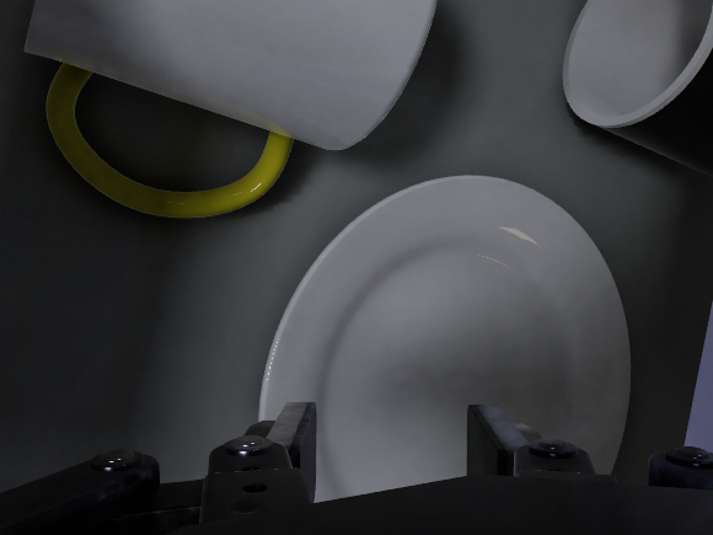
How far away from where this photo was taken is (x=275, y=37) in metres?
0.183

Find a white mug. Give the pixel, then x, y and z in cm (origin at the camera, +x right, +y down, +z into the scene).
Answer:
(269,57), at (-2.3, -5.6, 18.6)

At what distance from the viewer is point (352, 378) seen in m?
0.277

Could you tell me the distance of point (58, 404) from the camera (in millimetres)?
232

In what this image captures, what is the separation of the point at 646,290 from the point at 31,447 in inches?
11.65

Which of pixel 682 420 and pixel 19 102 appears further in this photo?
pixel 682 420

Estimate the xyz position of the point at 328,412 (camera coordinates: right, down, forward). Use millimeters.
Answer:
(-11, 57, 272)

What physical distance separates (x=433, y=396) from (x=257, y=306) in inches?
3.49

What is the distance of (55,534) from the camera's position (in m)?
0.084

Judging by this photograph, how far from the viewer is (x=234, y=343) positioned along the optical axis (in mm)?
259

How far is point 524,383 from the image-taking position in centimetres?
32.0

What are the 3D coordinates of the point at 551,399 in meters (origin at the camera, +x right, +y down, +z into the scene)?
(0.093, 0.063, 0.327)

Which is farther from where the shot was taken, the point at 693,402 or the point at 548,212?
the point at 548,212

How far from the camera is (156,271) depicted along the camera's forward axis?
244mm

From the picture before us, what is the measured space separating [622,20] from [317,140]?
19.0 centimetres

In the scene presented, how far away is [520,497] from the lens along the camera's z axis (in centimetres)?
2.0

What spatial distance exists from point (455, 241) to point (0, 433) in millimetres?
182

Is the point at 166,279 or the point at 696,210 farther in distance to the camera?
the point at 696,210
